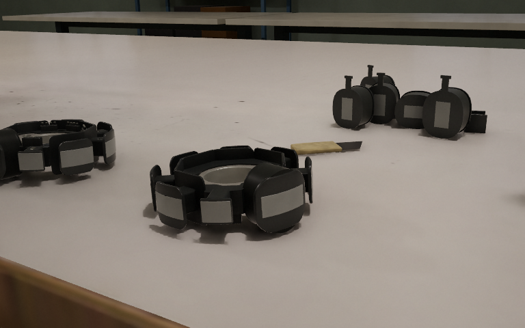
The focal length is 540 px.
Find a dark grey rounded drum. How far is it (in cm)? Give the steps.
Pixel: (437, 121)
Edge pixels: (431, 135), (461, 88)
Apparent span = sqrt((461 - 431)^2 + (135 - 88)^2) = 56 px
True span: about 4.2 cm
Depth = focal length * true span / apparent span = 540 * 4.2 / 56 = 40.5 cm
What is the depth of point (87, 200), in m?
0.307
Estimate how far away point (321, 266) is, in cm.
23.0
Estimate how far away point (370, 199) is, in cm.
30.2
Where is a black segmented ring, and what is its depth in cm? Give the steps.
Pixel: (195, 196)
Edge pixels: (150, 186), (313, 190)
Apparent span = sqrt((313 - 150)^2 + (190 - 186)^2) = 163 px
True span: about 8.2 cm
Depth = focal length * true span / apparent span = 540 * 8.2 / 163 = 27.2 cm
